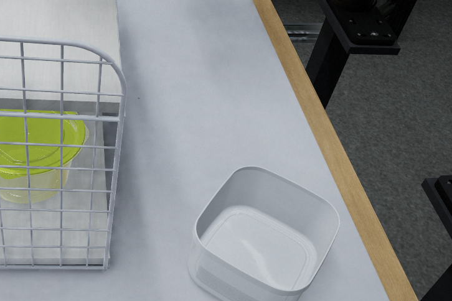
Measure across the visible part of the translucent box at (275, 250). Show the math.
Physical span ≈ 12.6 cm
Opposite edges: (203, 209), (316, 274)
Apparent span = √((316 − 203)² + (274 − 209)²) = 130 px
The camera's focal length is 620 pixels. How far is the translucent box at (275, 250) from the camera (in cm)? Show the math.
Depth = focal length × physical span ÷ apparent span = 620 × 12.6 ÷ 130 = 60.1 cm
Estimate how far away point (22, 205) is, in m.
0.583
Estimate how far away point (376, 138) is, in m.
1.738
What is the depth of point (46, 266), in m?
0.554
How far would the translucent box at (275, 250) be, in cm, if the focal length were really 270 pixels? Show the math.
Depth = focal length × physical span ÷ apparent span = 270 × 12.6 ÷ 130 = 26.2 cm
